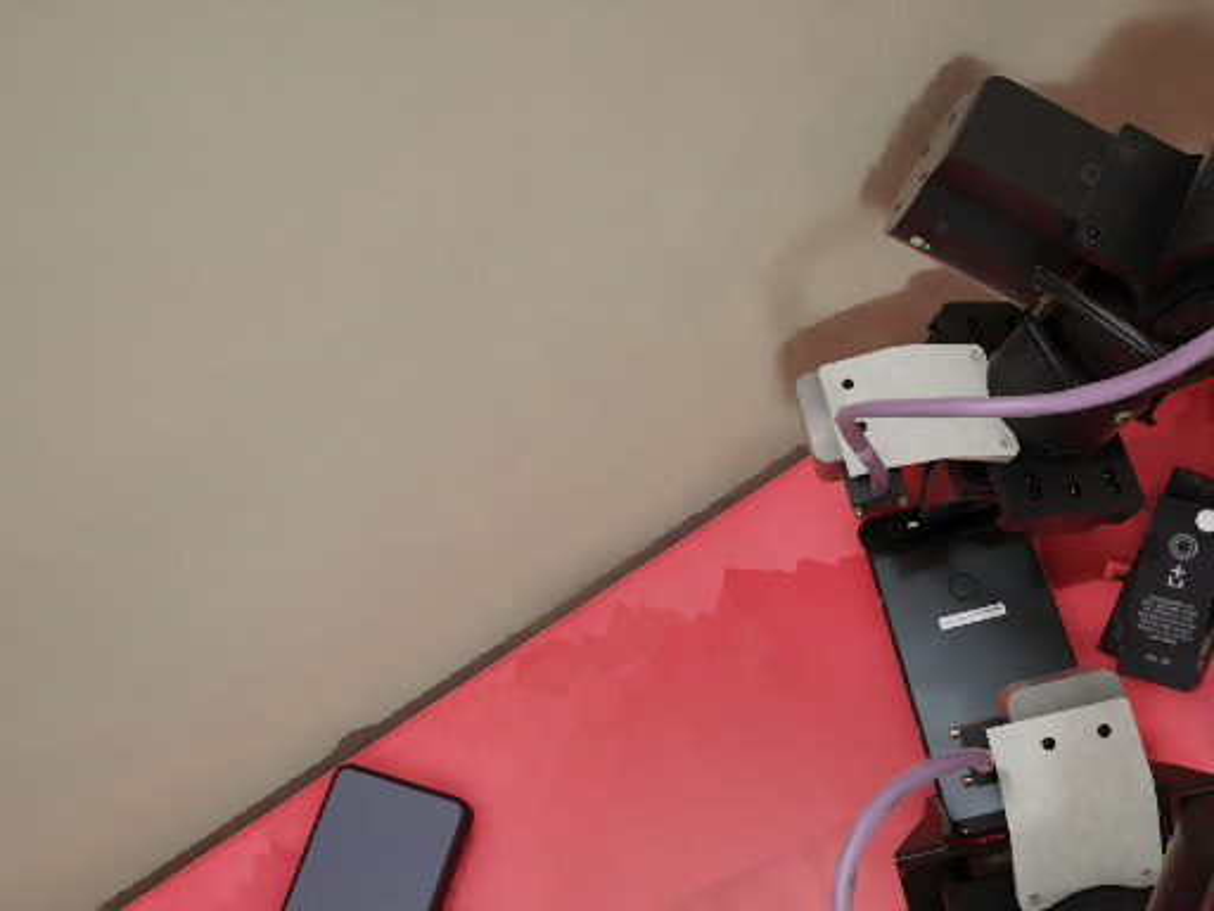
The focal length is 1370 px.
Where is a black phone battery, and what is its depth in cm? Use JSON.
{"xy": [1189, 580], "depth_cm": 62.1}
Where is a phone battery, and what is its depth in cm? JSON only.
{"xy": [1198, 489], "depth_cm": 64.1}
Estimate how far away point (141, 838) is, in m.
0.667
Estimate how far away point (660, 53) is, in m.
0.431
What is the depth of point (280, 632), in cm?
58.5
